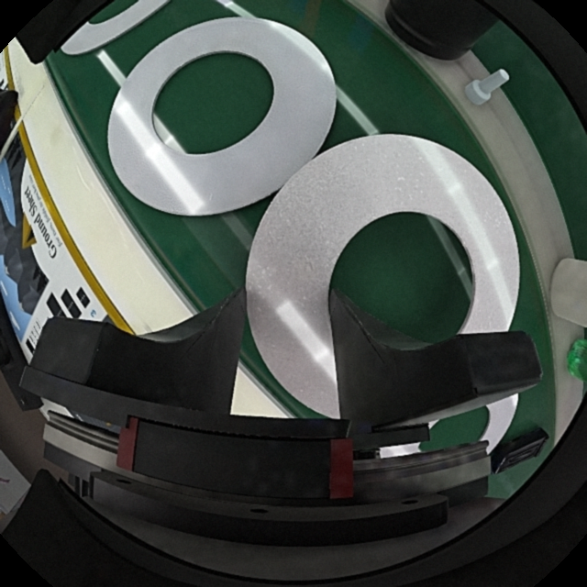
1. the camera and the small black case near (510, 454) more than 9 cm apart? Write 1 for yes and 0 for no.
1
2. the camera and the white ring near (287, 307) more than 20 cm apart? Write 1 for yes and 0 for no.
0
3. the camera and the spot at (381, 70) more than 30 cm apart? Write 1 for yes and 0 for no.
0
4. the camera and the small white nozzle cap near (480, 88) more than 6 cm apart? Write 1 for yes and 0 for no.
1
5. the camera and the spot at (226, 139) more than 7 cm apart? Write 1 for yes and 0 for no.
1
